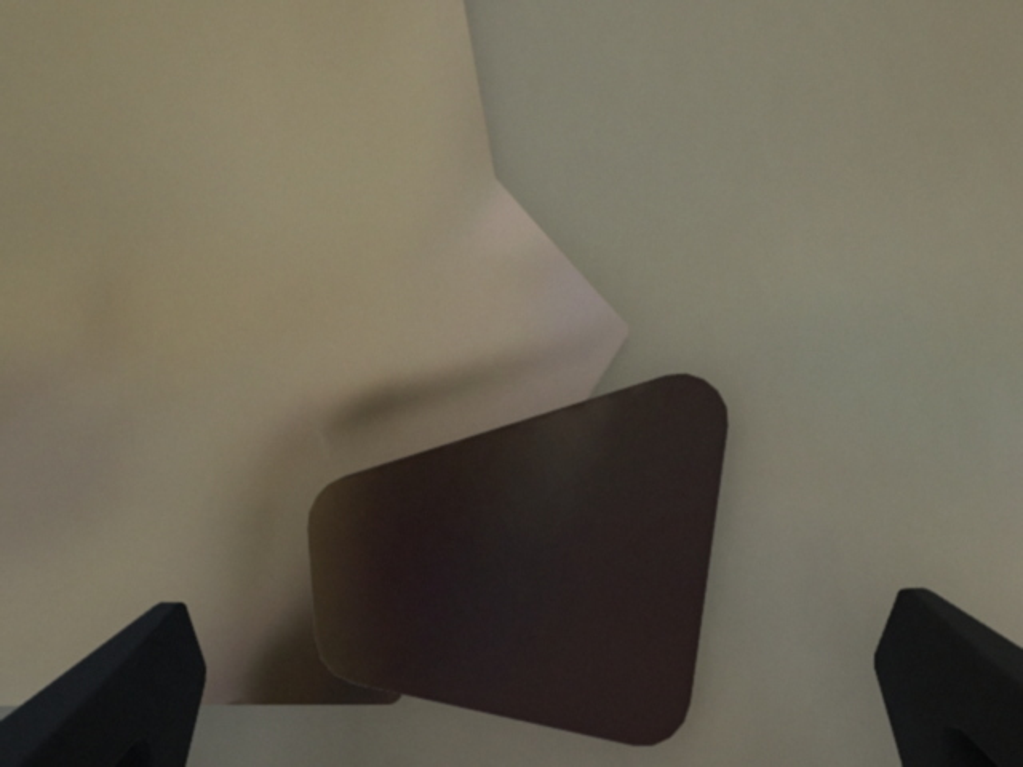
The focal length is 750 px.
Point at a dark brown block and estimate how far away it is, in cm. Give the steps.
Position in the image: (571, 600)
Endpoints: (308, 512), (709, 566)
Size in the image = sqrt((709 - 308)^2 + (566 - 512)^2) = 405 px
Actual size ≈ 6.5 cm
Depth = focal length * actual size / size in the image = 750 * 6.5 / 405 = 12.0 cm
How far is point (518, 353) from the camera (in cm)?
13.8
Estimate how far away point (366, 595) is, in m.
0.12
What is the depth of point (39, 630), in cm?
12.3
